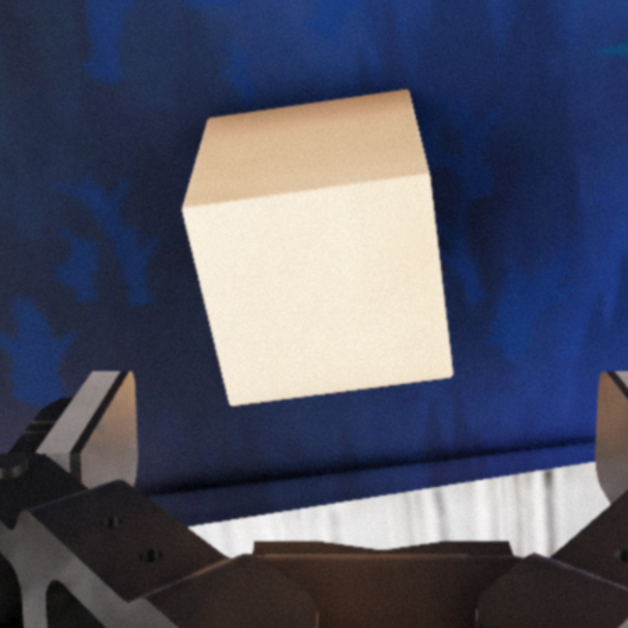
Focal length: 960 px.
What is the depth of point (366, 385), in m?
0.251
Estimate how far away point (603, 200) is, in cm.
29.5
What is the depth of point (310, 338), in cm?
24.4
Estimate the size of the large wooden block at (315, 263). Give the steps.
Real size ≈ 8.1 cm
Edge pixels: (293, 106), (334, 391)
Apparent size = √((334 − 293)² + (391 − 106)²) = 288 px
